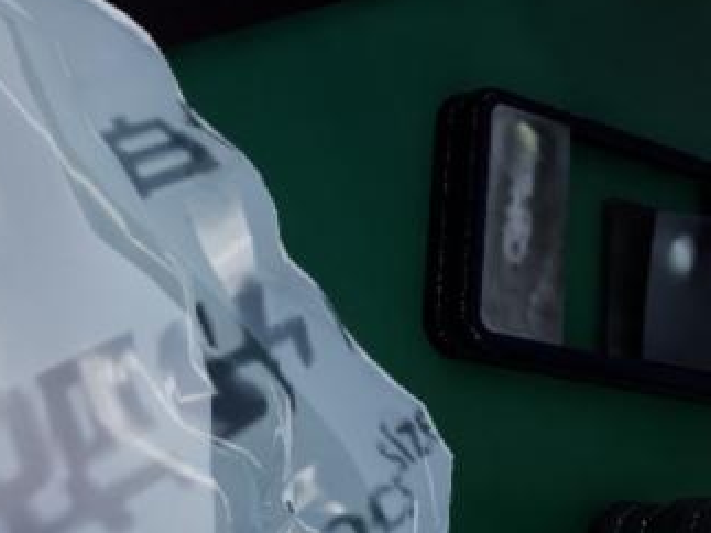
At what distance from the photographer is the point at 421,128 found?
336 mm

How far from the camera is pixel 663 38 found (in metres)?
0.396

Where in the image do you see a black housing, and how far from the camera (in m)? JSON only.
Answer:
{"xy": [509, 283], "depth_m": 0.328}

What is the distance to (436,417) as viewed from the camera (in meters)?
0.325

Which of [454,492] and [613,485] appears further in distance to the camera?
[613,485]

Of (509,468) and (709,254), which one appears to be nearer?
(509,468)

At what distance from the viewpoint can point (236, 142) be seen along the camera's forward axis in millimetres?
303

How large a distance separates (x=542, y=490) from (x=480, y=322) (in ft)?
0.177

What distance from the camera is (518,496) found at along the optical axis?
1.105 ft

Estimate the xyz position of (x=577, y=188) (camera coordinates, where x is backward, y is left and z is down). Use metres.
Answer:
(-0.365, -0.065, -0.023)

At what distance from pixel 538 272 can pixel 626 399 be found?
2.20 inches

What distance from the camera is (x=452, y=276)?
0.324m

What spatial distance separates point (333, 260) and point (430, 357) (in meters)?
0.037

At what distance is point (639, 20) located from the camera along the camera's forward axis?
15.37 inches

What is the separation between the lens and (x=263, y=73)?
310mm

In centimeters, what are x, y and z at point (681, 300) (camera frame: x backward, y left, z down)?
(-36.4, -9.5, 1.0)

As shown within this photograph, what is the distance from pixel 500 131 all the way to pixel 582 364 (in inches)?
2.63
